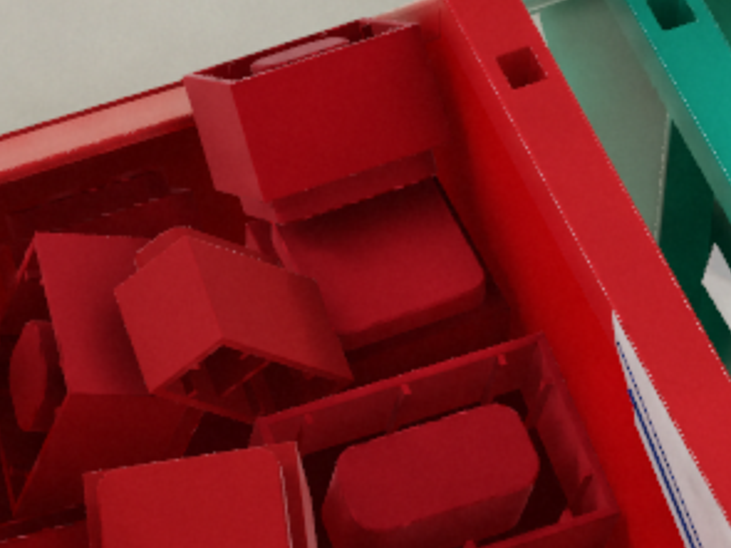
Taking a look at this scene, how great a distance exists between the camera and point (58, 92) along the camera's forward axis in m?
0.823

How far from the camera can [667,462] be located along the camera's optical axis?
689 millimetres

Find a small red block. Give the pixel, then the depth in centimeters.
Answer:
(219,321), 70.7 centimeters

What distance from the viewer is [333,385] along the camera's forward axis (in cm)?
72.9

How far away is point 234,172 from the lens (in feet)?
2.445

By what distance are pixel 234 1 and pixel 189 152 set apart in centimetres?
5.5

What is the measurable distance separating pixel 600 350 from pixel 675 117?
0.040 m

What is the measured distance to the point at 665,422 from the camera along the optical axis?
0.685m

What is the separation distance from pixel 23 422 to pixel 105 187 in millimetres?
54

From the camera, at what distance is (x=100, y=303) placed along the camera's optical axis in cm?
72.6

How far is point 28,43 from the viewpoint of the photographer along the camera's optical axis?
829mm

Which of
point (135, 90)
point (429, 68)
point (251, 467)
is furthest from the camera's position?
point (135, 90)

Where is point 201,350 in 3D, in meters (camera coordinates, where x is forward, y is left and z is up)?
(0.707, 0.024, -0.011)

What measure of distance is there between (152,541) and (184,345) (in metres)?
0.036

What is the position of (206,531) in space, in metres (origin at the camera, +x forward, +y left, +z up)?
(0.686, 0.022, -0.036)

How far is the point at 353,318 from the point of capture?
733 millimetres

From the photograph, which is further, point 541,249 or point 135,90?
point 135,90

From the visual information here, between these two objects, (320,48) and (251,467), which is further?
(320,48)
